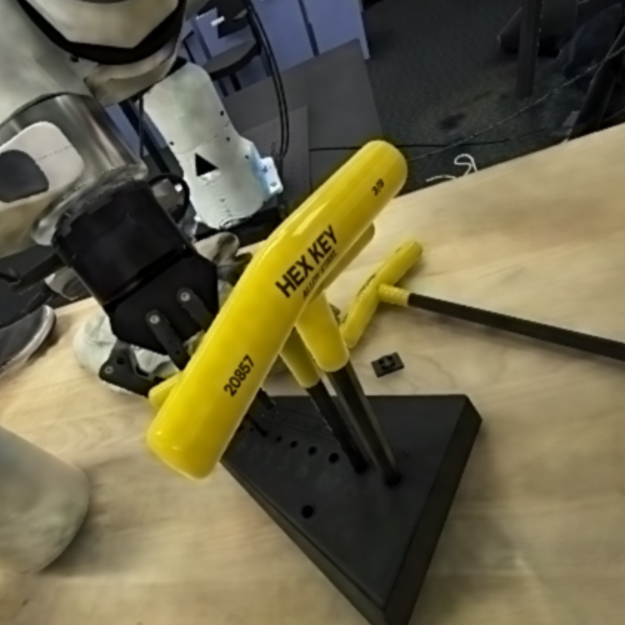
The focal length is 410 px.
| measured depth of the surface at (299, 397) | 32 centimetres. |
| depth at the surface at (154, 607) | 26 centimetres. |
| estimated depth of the surface at (362, 62) | 122 centimetres. |
| closer: the surface at (393, 495) or the surface at (228, 474) | The surface at (393, 495). |
